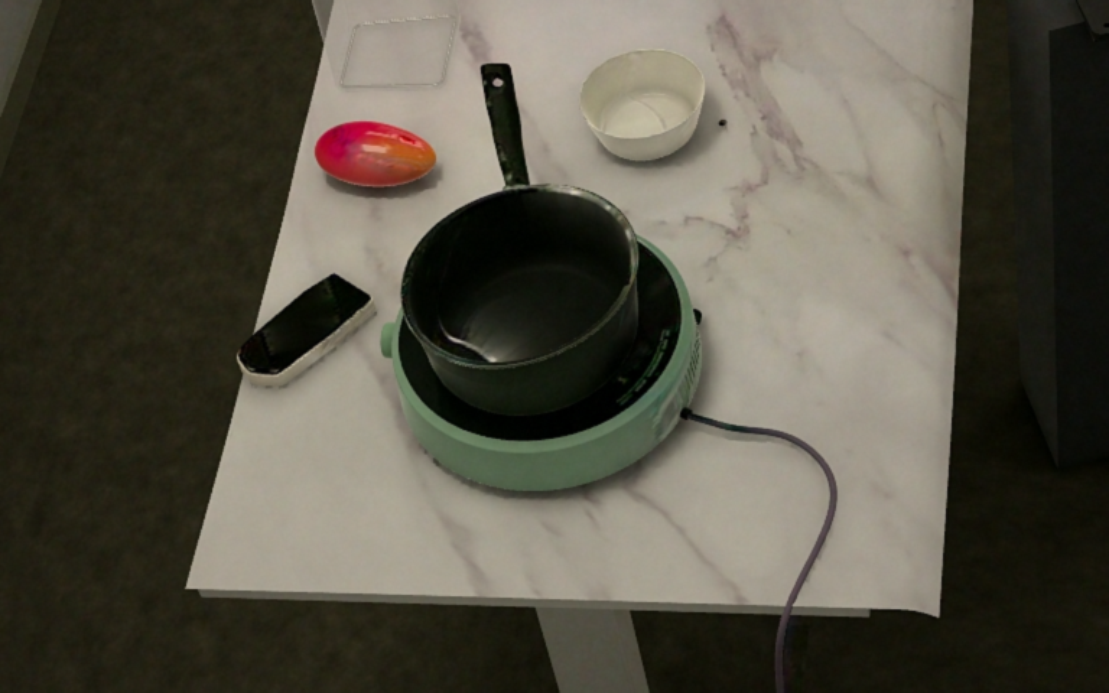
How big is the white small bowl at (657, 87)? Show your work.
True span ≈ 11.6 cm
Edge pixels: (579, 104), (701, 104)
Apparent span = 701 − 579 = 122 px
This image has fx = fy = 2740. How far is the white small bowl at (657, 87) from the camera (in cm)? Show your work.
Distance from the camera = focal length × true span ÷ apparent span = 2740 × 11.6 ÷ 122 = 260.5 cm
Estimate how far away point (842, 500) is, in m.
2.317
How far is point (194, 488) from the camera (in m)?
3.354
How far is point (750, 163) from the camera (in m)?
2.573
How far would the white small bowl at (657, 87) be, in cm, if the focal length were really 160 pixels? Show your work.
Distance from the camera = focal length × true span ÷ apparent span = 160 × 11.6 ÷ 122 = 15.2 cm
